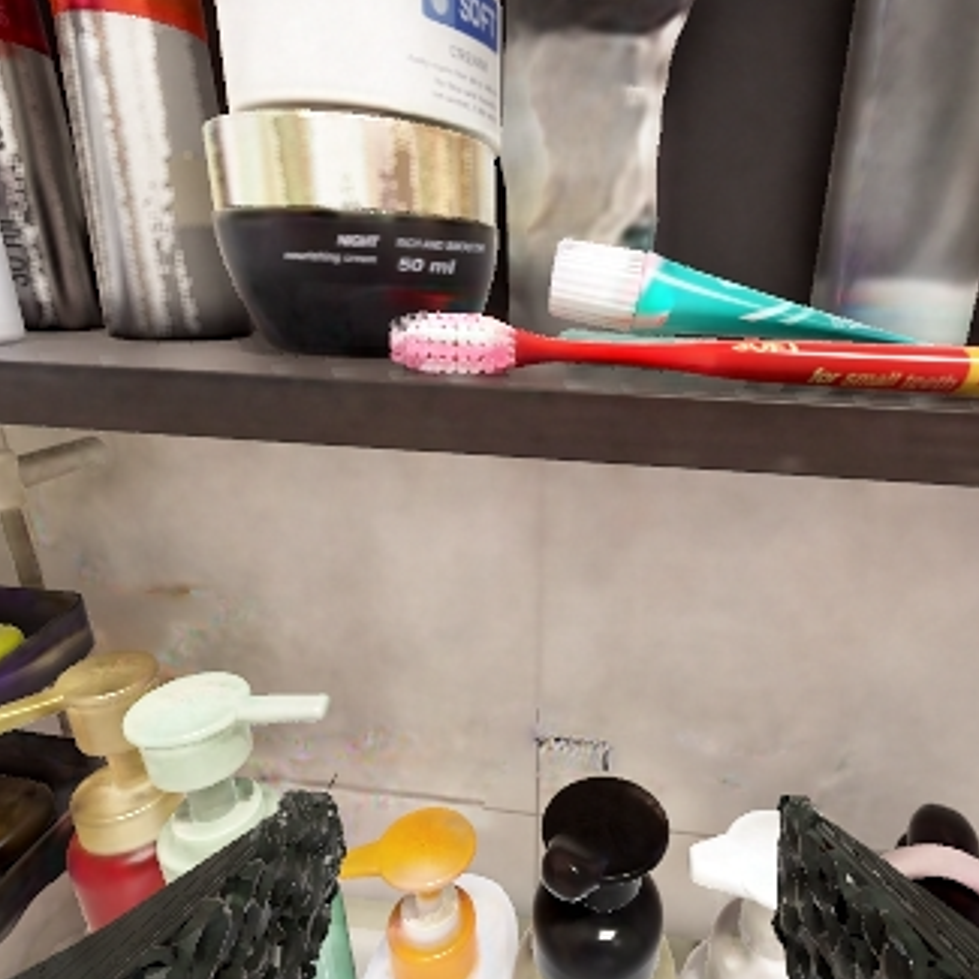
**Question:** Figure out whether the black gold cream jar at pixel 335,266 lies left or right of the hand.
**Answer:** left

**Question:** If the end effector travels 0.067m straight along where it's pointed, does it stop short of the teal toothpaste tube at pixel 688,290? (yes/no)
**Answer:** Yes

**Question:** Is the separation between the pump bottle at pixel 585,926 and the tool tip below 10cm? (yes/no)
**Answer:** No

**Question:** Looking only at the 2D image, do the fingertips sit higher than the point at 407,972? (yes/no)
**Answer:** Yes

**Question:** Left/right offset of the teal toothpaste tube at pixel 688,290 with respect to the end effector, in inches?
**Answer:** right 1.2

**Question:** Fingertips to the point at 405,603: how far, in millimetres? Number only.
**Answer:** 216

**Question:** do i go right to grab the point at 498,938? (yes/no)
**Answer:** No

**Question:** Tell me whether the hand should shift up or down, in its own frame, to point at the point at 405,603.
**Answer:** down

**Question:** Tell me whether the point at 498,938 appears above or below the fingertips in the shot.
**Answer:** Below

